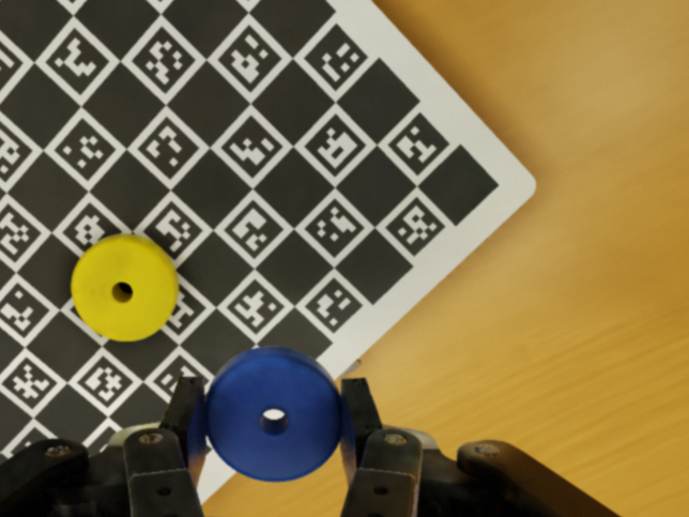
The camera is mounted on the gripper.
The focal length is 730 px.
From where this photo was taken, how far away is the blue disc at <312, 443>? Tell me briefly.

About 198 millimetres.

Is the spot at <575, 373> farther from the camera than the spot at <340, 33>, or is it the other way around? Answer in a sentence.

The spot at <575, 373> is deeper.

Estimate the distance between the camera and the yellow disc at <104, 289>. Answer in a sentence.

I'd say 246 millimetres.

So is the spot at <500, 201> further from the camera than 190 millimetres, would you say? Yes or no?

yes

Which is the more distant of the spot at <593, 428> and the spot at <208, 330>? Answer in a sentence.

The spot at <593, 428> is more distant.

